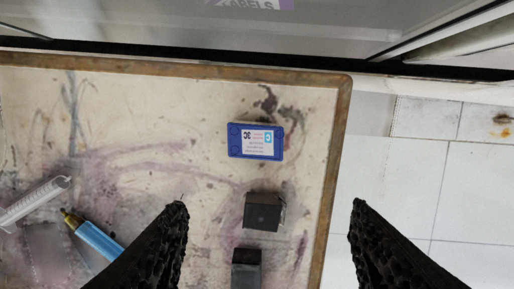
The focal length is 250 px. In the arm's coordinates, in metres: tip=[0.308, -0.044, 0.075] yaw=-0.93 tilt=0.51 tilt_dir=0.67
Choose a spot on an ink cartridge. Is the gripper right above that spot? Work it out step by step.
Ink cartridge: pixel (242, 141)
Where the gripper would land: (264, 159)
Error right in the image ≈ -0.016 m
Error up in the image ≈ 0.015 m
Image right, in the arm's axes = (cos(yaw), sin(yaw)) = (cos(-0.93), sin(-0.93)) = (0.598, -0.802)
Image up, in the arm's axes = (-sin(yaw), cos(yaw)) = (0.802, 0.598)
Move = error right * image right + error up * image up = -0.016 * (0.598, -0.802) + 0.015 * (0.802, 0.598) = (0.002, 0.022) m
Target = tip + move = (0.308, -0.044) + (0.002, 0.022) = (0.310, -0.022) m
Length of the move = sqrt(0.002^2 + 0.022^2) = 0.022 m
Lined up (within 0.02 m)? 0.022 >= 0.02, so no
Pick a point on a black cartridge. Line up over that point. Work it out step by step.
Black cartridge: pixel (270, 217)
Where the gripper would land: (264, 159)
Error right in the image ≈ 0.005 m
Error up in the image ≈ -0.054 m
Image right, in the arm's axes = (cos(yaw), sin(yaw)) = (cos(-0.93), sin(-0.93)) = (0.598, -0.802)
Image up, in the arm's axes = (-sin(yaw), cos(yaw)) = (0.802, 0.598)
Move = error right * image right + error up * image up = 0.005 * (0.598, -0.802) + (-0.054) * (0.802, 0.598) = (-0.040, -0.036) m
Target = tip + move = (0.308, -0.044) + (-0.040, -0.036) = (0.268, -0.080) m
Length of the move = sqrt((-0.040)^2 + (-0.036)^2) = 0.054 m
Lined up to begin with (within 0.02 m)? 0.054 >= 0.02, so no
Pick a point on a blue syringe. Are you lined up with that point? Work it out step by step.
Blue syringe: pixel (113, 251)
Where the gripper would land: (264, 159)
Error right in the image ≈ -0.145 m
Error up in the image ≈ -0.097 m
Image right, in the arm's axes = (cos(yaw), sin(yaw)) = (cos(-0.93), sin(-0.93)) = (0.598, -0.802)
Image up, in the arm's axes = (-sin(yaw), cos(yaw)) = (0.802, 0.598)
Move = error right * image right + error up * image up = -0.145 * (0.598, -0.802) + (-0.097) * (0.802, 0.598) = (-0.165, 0.058) m
Target = tip + move = (0.308, -0.044) + (-0.165, 0.058) = (0.143, 0.014) m
Length of the move = sqrt((-0.165)^2 + 0.058^2) = 0.175 m
Lined up (within 0.02 m)? 0.175 >= 0.02, so no
